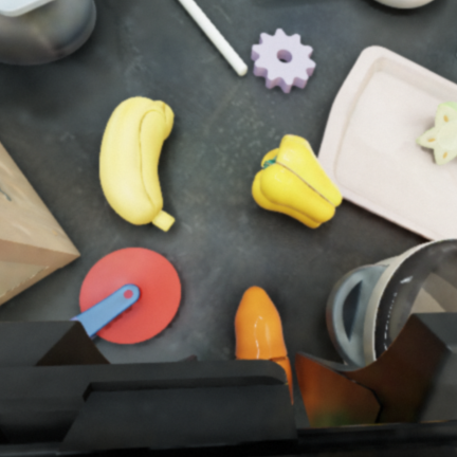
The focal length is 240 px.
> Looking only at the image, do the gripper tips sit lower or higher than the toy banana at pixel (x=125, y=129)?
lower
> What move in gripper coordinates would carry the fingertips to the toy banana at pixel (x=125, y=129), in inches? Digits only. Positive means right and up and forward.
(-2.7, +5.1, +2.2)
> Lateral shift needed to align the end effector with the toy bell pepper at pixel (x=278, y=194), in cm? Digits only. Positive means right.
+2.1
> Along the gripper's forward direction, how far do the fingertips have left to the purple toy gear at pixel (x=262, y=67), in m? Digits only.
0.131
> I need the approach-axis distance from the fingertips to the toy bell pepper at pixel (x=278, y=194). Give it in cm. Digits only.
3.5
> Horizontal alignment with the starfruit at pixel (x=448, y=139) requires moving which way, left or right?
right
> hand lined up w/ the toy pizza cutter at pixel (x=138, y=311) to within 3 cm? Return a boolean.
false
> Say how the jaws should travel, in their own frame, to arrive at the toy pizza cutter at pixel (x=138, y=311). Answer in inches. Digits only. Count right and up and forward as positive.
(-2.6, +1.0, +0.7)
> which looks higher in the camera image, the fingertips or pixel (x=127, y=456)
the fingertips
